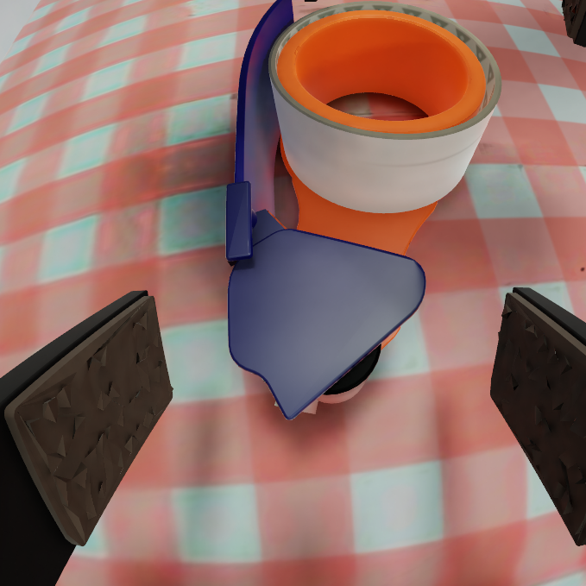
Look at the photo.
Does the hand's line of travel pass the small white tape roll at [312, 149] at a distance of 30 millimetres or less?
No
point [311, 35] less than 300 millimetres from the end effector fingertips
Yes
Determine how far the end effector tips are from point [349, 243]. Tell me briefly.
24 millimetres in a straight line.
